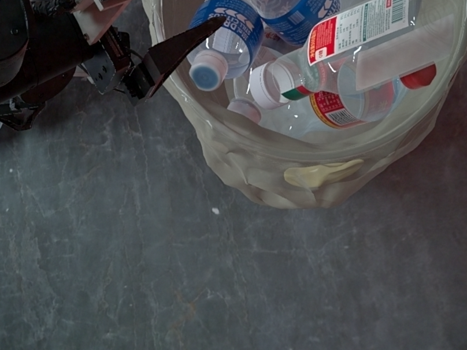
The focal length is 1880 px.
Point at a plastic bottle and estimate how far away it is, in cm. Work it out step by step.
Pixel: (403, 40)
Endpoints: (346, 8), (378, 85)
Apparent span = √((378 − 346)² + (85 − 8)²) = 83 px
True span ≈ 7.1 cm
Distance from the camera = focal length × true span / apparent span = 1880 × 7.1 / 83 = 160.8 cm
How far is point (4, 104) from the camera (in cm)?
168.3
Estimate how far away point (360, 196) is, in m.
1.79
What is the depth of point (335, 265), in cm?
178.1
